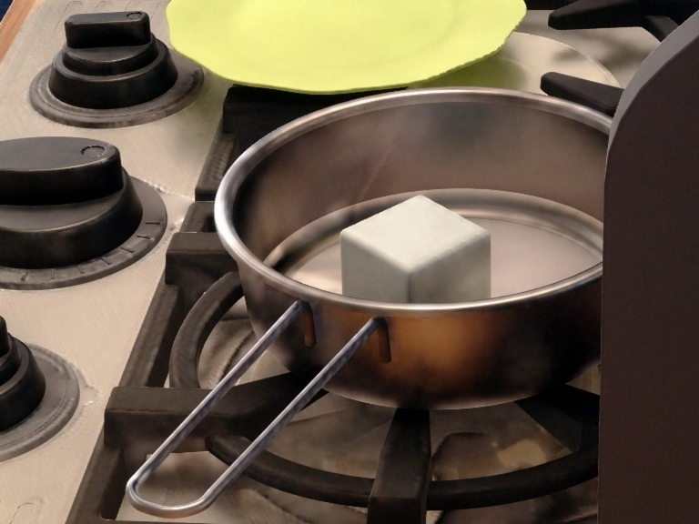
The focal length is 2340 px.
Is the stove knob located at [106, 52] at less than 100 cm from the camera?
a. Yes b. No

a

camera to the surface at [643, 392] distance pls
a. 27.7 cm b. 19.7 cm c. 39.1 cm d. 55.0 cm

c

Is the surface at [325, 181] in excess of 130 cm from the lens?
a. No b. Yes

a

